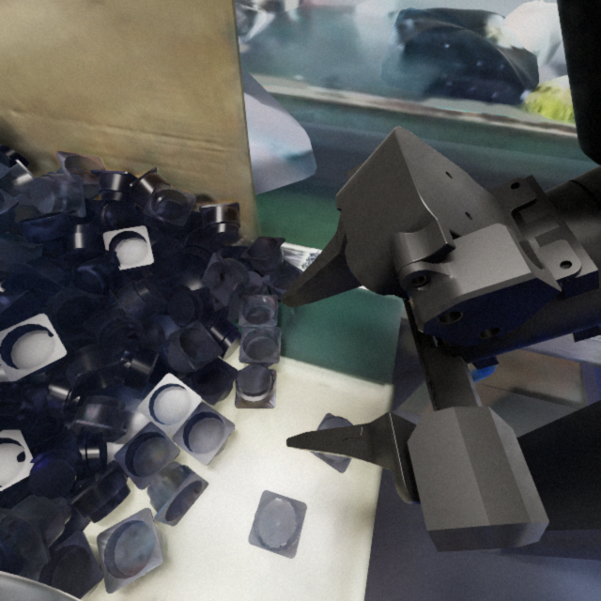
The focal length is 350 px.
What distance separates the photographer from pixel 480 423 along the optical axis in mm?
115

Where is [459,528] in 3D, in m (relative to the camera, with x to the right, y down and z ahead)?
(0.046, 0.066, 0.102)

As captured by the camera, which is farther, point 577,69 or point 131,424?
point 131,424

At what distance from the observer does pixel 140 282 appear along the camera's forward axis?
1.159 feet

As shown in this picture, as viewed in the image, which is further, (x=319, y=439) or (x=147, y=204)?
(x=147, y=204)

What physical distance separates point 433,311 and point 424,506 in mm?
64

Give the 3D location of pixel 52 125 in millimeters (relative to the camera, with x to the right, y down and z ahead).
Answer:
(-265, -187, 378)

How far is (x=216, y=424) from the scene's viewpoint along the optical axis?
0.350 metres

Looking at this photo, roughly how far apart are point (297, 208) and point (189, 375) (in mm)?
359

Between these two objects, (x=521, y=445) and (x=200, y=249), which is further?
(x=521, y=445)

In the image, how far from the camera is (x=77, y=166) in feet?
1.299

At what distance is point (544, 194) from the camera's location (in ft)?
0.432

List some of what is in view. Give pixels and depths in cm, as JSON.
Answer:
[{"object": "grey flanged cylinder", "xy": [161, 411], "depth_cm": 34.7}]

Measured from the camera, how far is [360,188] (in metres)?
0.119

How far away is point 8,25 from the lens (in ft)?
1.004

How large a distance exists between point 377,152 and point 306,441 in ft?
0.431

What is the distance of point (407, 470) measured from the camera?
12.3 centimetres

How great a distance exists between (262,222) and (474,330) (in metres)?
0.523
